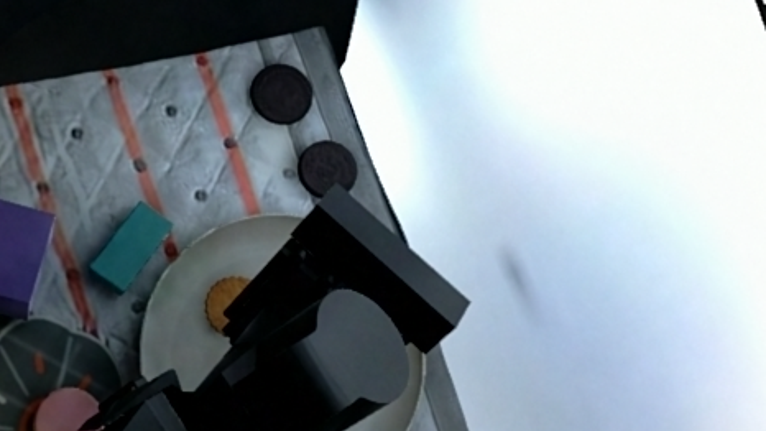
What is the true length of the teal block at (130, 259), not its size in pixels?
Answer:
6.1 cm
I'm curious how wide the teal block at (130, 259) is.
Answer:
2.9 cm
